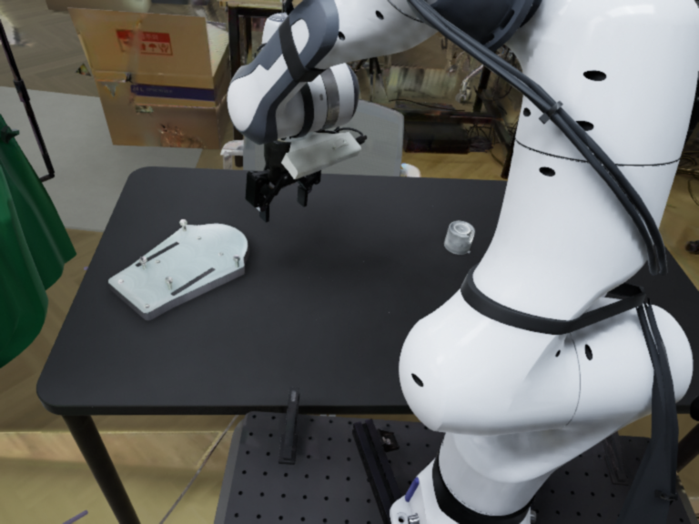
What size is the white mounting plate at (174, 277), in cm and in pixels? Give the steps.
Actual span ≈ 28.2 cm
Edge pixels: (116, 294), (242, 232)
Span in the image = √((242 − 116)² + (294 − 232)²) = 140 px
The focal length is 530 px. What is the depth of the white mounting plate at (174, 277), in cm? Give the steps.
Depth = focal length × actual span / span in the image = 530 × 28.2 / 140 = 106.8 cm
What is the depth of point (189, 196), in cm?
125.7
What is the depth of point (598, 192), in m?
0.344
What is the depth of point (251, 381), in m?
0.896
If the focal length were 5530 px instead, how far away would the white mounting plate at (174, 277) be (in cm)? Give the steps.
Depth = focal length × actual span / span in the image = 5530 × 28.2 / 140 = 1113.9 cm
